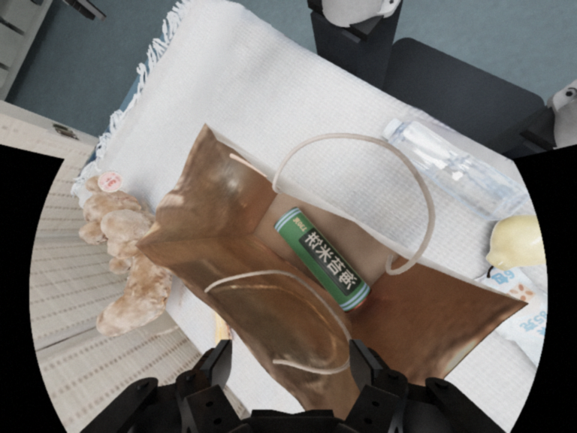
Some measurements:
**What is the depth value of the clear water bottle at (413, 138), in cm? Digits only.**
34.4

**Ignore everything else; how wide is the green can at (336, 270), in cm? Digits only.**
6.1

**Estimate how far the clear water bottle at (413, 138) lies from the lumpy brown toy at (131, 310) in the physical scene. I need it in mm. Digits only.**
591

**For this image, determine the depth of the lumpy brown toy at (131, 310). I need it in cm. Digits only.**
38.2

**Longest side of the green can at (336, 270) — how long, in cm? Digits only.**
20.5

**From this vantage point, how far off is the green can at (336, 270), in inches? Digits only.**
14.1

